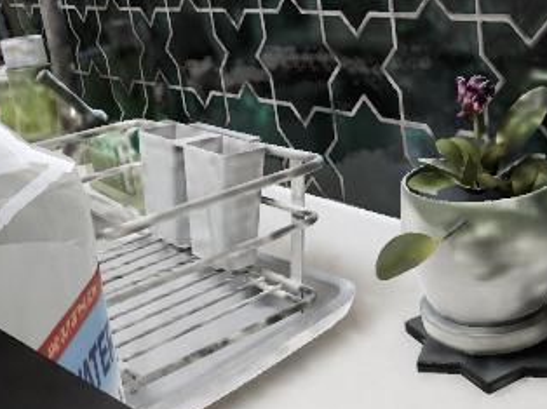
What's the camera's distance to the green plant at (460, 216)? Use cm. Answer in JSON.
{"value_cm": 48.2}
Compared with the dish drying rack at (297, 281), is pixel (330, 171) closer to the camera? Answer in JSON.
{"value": false}
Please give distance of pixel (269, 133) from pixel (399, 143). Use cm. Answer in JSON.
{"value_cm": 22.7}
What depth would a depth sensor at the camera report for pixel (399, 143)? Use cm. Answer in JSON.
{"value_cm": 76.6}
